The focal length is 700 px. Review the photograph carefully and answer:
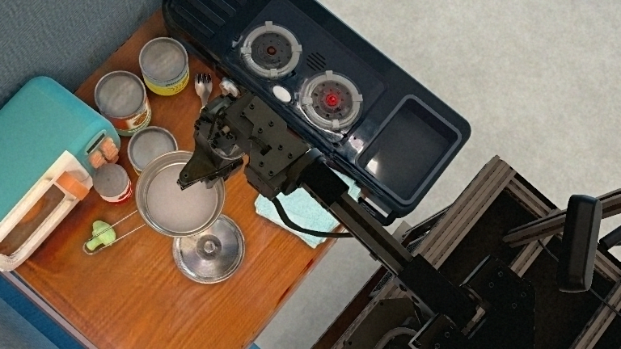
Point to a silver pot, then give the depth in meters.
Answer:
(193, 203), 0.790 meters

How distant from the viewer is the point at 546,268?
1071 millimetres

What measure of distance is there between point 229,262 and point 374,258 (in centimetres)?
40.2

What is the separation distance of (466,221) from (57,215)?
57.6 cm

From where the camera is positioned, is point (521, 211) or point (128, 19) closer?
point (128, 19)

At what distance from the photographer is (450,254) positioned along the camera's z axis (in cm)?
105.7

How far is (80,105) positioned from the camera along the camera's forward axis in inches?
33.64

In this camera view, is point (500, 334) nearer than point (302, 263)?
Yes

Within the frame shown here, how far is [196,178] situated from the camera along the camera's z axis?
2.342ft

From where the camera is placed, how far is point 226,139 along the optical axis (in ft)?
2.090

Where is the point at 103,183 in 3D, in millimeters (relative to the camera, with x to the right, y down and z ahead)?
(-269, 12, 913)

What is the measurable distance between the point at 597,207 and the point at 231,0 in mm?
595

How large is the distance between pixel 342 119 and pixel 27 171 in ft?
1.370

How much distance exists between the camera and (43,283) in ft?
3.062

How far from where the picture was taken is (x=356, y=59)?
1020 mm

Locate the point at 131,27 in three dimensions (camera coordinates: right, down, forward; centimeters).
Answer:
(-26.3, -21.5, 103.3)

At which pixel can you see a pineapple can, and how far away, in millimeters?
[158, 55], 975 millimeters

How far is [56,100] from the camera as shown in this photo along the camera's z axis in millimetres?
840

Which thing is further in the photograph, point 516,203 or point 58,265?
point 516,203
